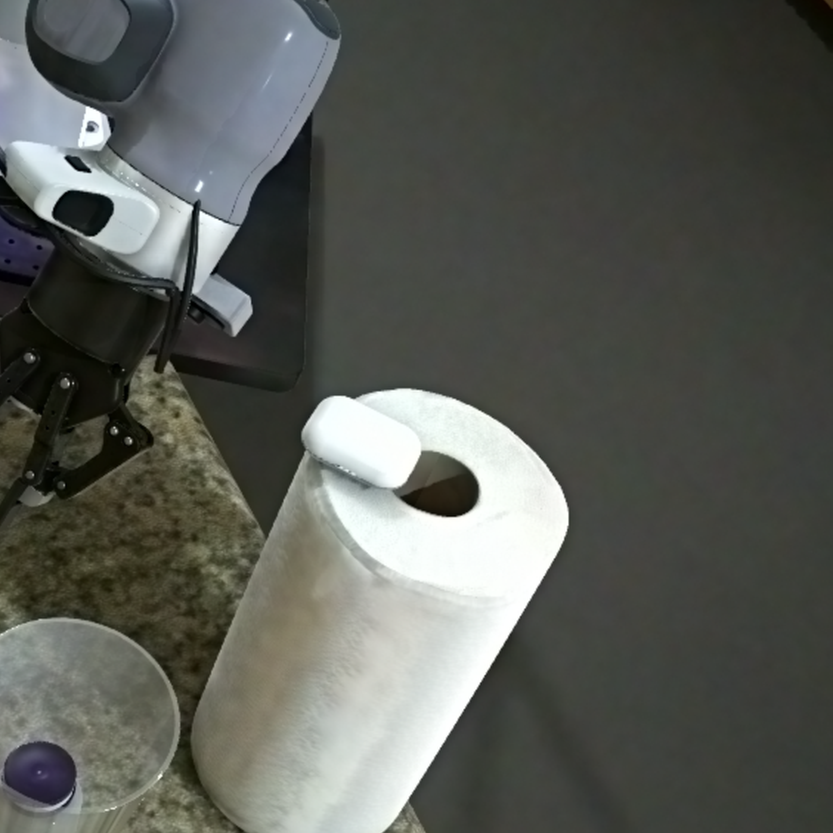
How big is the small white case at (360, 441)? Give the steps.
Real size: about 5.9 cm
Edges: (310, 417), (413, 468)
Size in pixels = sqrt((413 - 310)^2 + (468 - 417)^2) = 115 px
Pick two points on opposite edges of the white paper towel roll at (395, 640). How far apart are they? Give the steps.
Real size: about 13.7 cm
Edges: (258, 558), (476, 689)
Size in pixels = sqrt((476 - 258)^2 + (689 - 558)^2) = 254 px
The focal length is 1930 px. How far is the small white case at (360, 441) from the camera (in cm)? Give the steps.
Distance = focal length * real size / size in pixels = 1930 * 5.9 / 115 = 99.0 cm
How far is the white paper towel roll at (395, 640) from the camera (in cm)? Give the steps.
Distance = focal length * real size / size in pixels = 1930 * 13.7 / 254 = 104.1 cm
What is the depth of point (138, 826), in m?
1.145
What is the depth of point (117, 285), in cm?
105.1
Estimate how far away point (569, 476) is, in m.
2.746
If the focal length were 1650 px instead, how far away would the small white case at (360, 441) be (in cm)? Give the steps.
Distance = focal length * real size / size in pixels = 1650 * 5.9 / 115 = 84.7 cm
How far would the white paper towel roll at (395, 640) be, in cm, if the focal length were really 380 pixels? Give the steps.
Distance = focal length * real size / size in pixels = 380 * 13.7 / 254 = 20.5 cm
